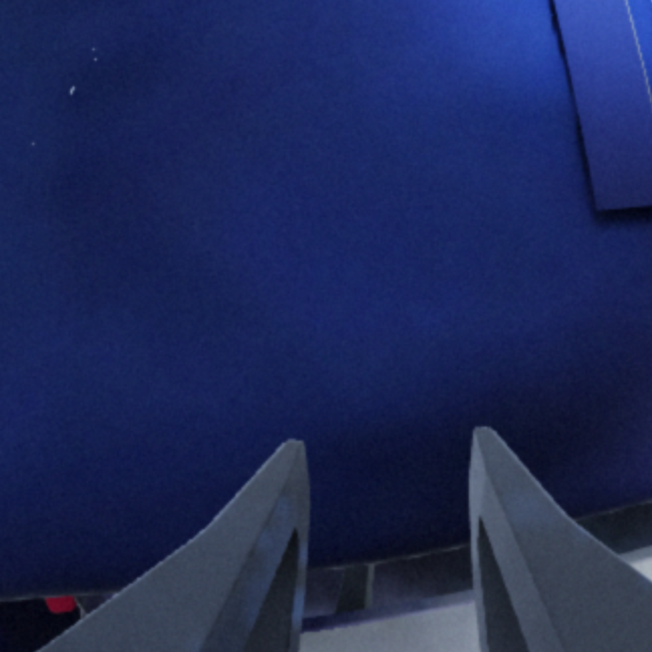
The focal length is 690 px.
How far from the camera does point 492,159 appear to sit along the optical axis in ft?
0.715

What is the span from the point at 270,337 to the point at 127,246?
6.0 cm

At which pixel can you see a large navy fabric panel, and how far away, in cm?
(172, 192), 22.6 cm

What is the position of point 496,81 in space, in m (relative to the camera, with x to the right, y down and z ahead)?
(0.056, -0.083, 0.219)

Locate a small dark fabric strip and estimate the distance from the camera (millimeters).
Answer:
(586,17), 216 millimeters

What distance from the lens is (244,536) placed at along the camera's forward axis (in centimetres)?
8.1

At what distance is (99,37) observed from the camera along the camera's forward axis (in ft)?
0.755

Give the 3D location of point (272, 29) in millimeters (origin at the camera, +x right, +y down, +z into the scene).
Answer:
(-21, -104, 229)

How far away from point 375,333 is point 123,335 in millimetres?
83

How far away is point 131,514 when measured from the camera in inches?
8.28

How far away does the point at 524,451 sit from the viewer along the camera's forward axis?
0.669 ft

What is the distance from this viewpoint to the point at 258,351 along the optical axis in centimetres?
21.3

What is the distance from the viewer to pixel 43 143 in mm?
230

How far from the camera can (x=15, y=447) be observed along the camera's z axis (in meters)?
0.216

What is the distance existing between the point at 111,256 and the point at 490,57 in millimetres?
146

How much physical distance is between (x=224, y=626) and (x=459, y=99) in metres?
0.195
